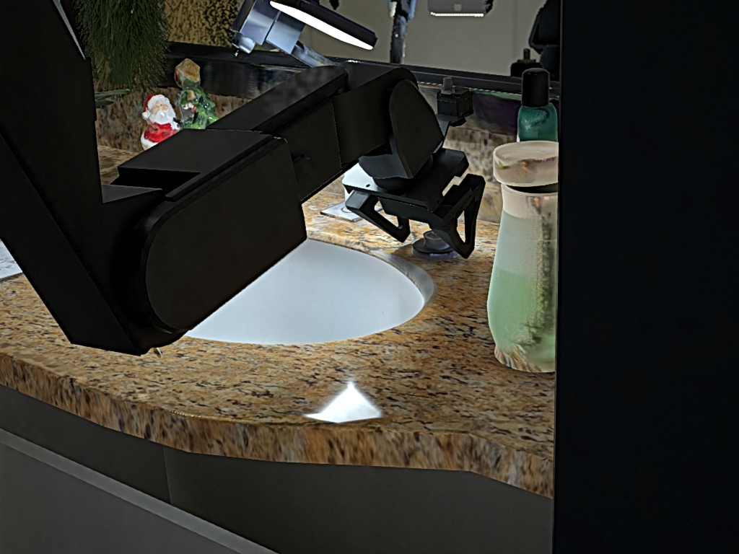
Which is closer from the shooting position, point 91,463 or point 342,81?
point 342,81

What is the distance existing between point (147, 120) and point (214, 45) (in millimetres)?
128

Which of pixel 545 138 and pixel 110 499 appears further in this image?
pixel 110 499

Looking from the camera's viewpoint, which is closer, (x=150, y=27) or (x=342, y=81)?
(x=342, y=81)

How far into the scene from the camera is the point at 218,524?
165.0 centimetres

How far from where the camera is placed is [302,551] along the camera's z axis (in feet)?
5.081

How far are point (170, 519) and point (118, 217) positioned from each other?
0.450m

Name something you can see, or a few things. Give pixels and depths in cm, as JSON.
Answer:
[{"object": "steel faucet", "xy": [262, 16], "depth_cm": 107.8}, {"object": "green artificial pine tree", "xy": [135, 40], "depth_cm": 126.5}]

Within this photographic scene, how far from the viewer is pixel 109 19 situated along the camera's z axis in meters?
1.261

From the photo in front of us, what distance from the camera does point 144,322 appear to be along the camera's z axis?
69.1 cm

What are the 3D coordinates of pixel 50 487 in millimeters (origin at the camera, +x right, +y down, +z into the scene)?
(-325, 215, 1155)

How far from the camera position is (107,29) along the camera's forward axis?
4.126 ft

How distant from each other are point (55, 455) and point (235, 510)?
49.7cm

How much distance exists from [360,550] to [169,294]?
2.834 ft

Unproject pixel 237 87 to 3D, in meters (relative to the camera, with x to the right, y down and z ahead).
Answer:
(-0.148, -0.214, 1.277)

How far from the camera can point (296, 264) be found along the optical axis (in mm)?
1180

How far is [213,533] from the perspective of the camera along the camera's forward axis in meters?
1.017

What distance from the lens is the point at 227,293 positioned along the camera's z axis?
736 mm
